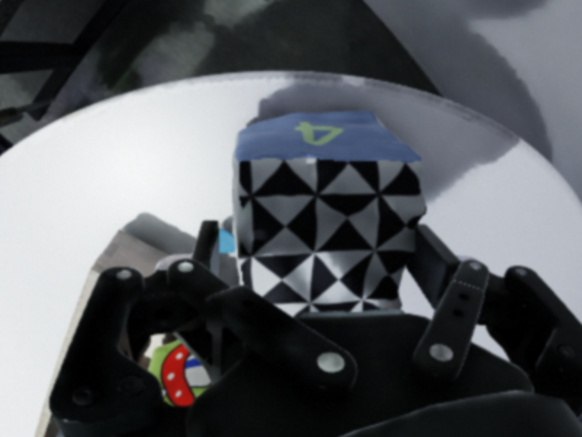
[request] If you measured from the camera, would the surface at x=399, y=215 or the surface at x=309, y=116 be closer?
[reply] the surface at x=399, y=215
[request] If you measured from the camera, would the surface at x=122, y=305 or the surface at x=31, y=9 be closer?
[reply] the surface at x=122, y=305
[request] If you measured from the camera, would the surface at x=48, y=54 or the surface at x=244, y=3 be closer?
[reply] the surface at x=48, y=54
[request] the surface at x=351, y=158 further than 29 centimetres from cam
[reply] no
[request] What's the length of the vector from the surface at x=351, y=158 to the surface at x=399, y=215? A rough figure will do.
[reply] 3 centimetres
